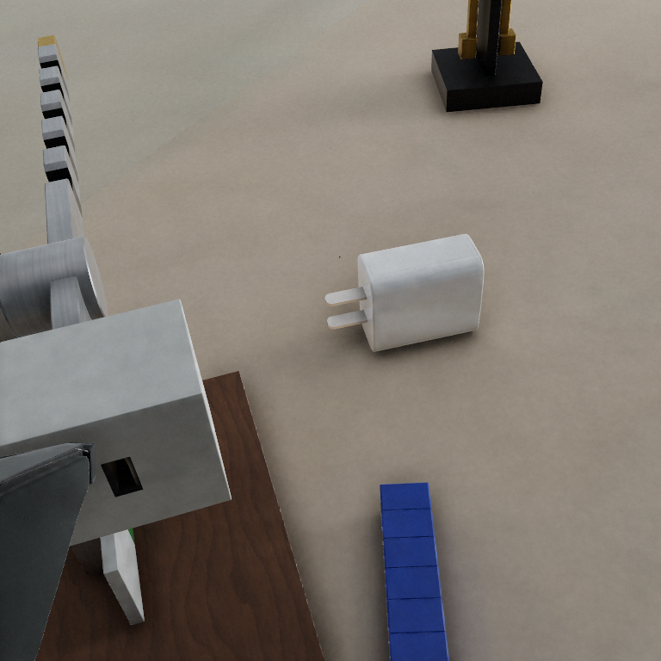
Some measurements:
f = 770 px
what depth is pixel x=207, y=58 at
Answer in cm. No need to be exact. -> It's roughly 53 cm from the lens.
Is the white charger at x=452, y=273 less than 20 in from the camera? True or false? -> True.
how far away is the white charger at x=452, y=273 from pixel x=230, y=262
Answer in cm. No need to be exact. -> 12 cm
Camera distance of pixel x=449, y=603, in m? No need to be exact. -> Its depth is about 0.24 m.
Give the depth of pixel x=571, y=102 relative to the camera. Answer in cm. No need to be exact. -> I'd estimate 46 cm.
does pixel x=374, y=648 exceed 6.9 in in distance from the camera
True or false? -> True.
